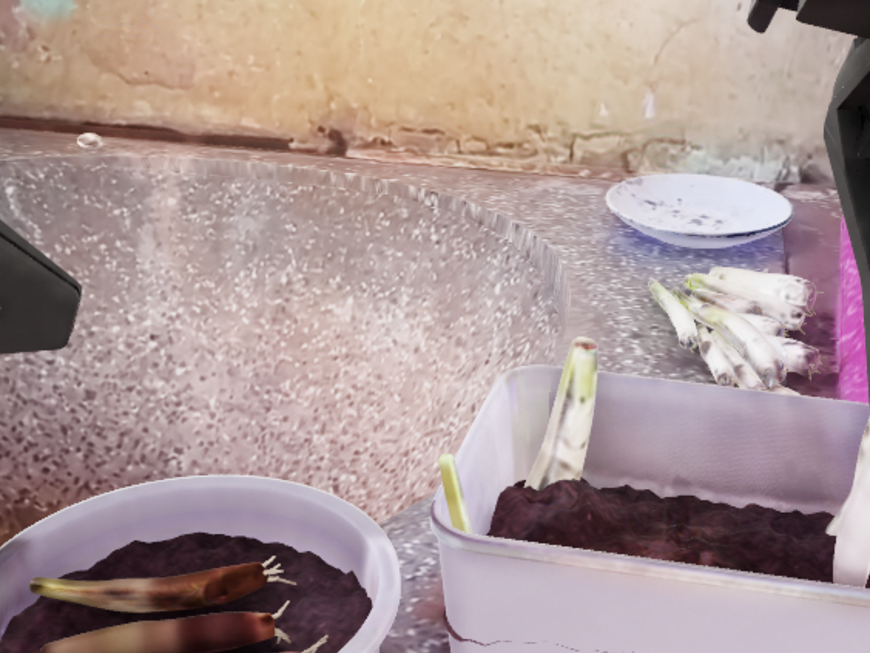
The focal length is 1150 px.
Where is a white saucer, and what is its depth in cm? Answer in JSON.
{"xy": [713, 198], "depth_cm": 69.6}
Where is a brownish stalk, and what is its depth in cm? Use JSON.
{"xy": [216, 635], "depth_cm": 27.2}
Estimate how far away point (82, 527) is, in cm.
30.1
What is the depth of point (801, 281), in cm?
56.4
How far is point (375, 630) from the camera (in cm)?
26.6
